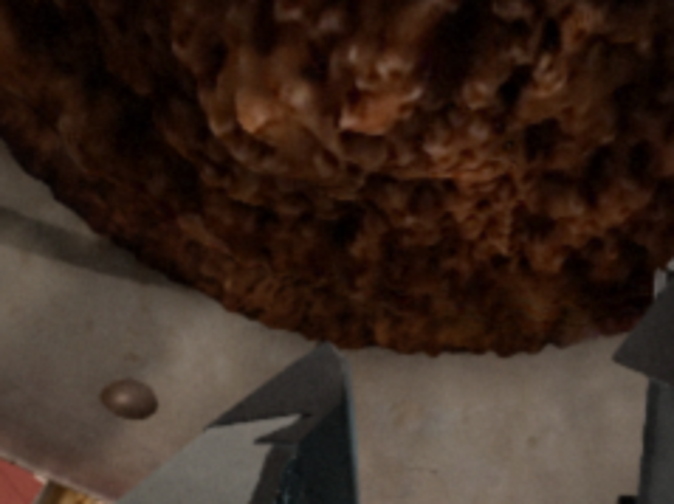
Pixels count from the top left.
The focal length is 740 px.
Is point (88, 449) nearer the camera than point (424, 364) is?

Yes.

Please report the distance between the lens and point (633, 429). [cm] No need to be exact. Digits only.

17

Say how far point (88, 449) is from point (32, 291). [cm] No need to be exact. Digits only.

5

Estimate depth: point (49, 446). [cm] No need to be exact. Digits only.

16

Estimate the camera's range to point (32, 291). [cm] No need to be exact. Digits only.

20

Tell me the distance between the camera and point (179, 347). [cm] No need to be exact. Digits only.

20

Estimate how far from the lens point (424, 257) is. [cm] No need to be exact. Digits only.

21

Q: distance between point (49, 446) and point (424, 257), in cm? No need to be exact. Digits only.

10

